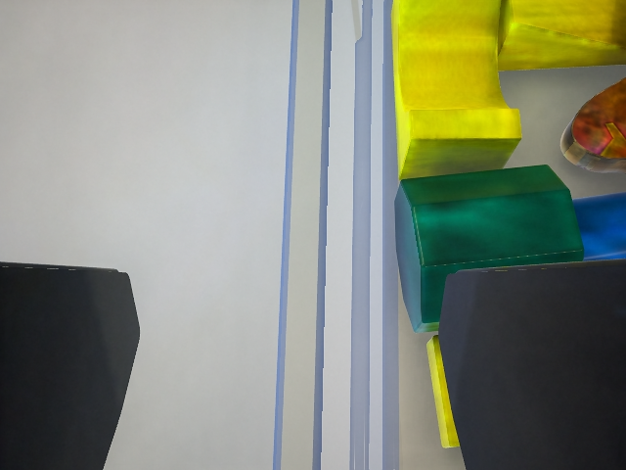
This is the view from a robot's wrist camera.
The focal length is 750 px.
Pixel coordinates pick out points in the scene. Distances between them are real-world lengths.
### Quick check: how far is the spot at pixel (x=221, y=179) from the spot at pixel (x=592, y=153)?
I get 11.0 cm.

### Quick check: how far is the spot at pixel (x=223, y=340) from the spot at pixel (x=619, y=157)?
About 12.6 cm apart.

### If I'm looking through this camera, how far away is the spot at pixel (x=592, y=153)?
It's 21.6 cm away.

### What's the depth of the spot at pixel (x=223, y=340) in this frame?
Close to 21.6 cm.

